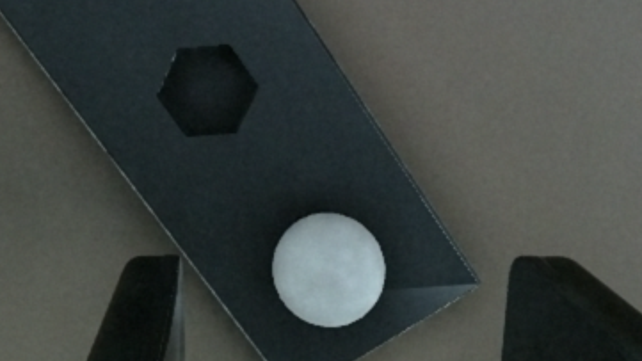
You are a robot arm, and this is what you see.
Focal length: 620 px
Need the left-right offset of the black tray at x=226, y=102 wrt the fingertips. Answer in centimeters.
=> Left: 1.5 centimeters.
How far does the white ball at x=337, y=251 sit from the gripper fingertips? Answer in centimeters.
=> 2.7 centimeters.
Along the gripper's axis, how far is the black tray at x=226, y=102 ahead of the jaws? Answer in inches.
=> 1.8 inches.
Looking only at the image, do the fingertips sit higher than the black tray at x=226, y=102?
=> No.
